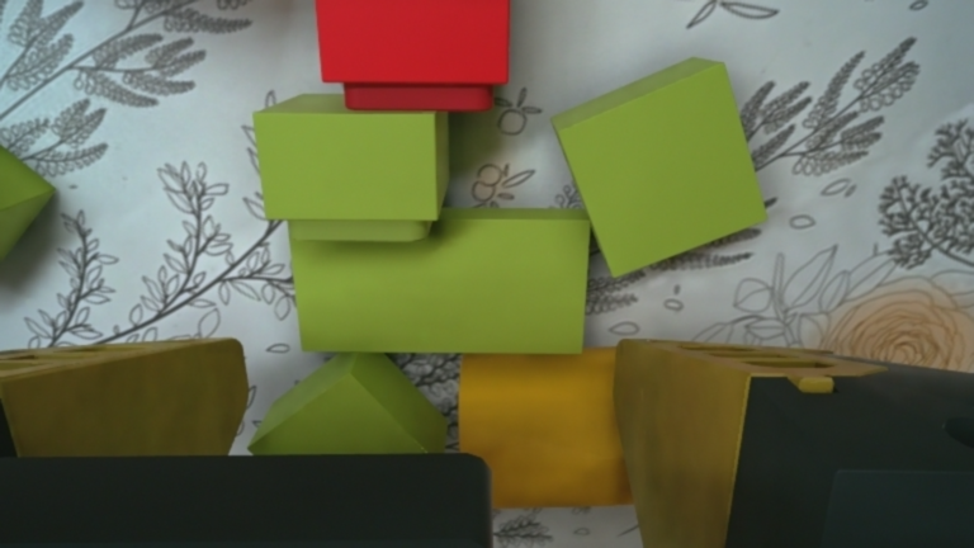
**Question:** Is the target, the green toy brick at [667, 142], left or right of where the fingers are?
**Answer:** Right.

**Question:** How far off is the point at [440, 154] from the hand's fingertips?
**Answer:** About 1.7 in.

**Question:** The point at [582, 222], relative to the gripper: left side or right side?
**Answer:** Right.

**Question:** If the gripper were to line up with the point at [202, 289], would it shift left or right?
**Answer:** Left.

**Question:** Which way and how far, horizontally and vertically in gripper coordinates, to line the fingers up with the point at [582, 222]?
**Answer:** Right 1.2 in, up 1.0 in.

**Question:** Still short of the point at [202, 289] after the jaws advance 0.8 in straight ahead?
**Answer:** Yes.

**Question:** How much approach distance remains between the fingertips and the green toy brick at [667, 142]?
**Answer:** About 0.2 in.

